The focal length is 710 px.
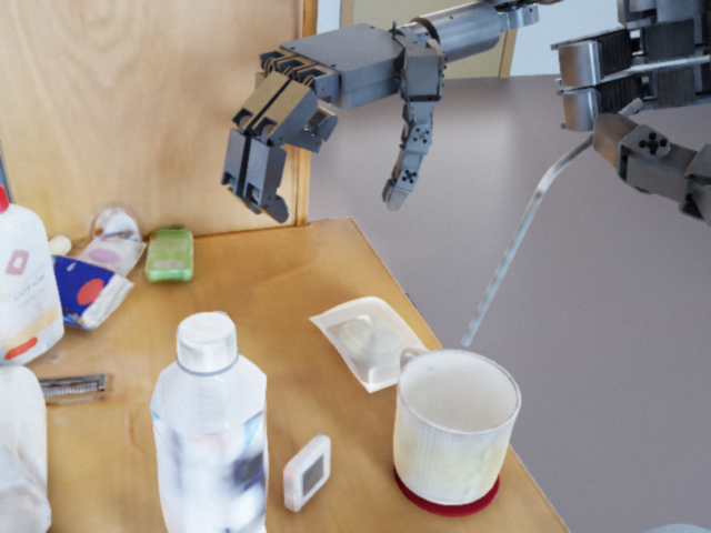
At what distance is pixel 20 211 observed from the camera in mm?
580

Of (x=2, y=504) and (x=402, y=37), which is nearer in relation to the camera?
(x=2, y=504)

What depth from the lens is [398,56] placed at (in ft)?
1.998

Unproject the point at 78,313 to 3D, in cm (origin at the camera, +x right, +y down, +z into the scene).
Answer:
(-25.9, 4.4, 66.6)

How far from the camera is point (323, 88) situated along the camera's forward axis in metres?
0.585

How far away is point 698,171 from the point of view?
360 millimetres

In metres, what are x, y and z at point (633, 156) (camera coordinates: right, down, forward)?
(0.150, -0.059, 0.383)

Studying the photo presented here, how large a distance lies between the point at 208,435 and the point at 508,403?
0.819ft

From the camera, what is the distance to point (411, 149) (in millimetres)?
627

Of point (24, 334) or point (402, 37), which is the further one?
point (402, 37)

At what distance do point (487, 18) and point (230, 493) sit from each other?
1.739ft

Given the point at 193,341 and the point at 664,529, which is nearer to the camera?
the point at 193,341

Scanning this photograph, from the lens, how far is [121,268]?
746mm

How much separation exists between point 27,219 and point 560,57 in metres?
0.430

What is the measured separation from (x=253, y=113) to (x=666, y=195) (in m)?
0.338

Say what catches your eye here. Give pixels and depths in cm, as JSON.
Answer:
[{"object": "white cup", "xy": [454, 408], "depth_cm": 57.1}, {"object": "long thin tube", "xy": [472, 327], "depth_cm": 48.8}, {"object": "water bottle", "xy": [217, 480], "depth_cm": 37.7}, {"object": "small white thermometer", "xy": [306, 478], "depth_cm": 50.7}, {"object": "translucent packet", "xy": [376, 340], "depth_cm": 64.9}]

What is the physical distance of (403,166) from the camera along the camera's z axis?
640 millimetres

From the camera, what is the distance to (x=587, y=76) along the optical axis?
1.308 ft
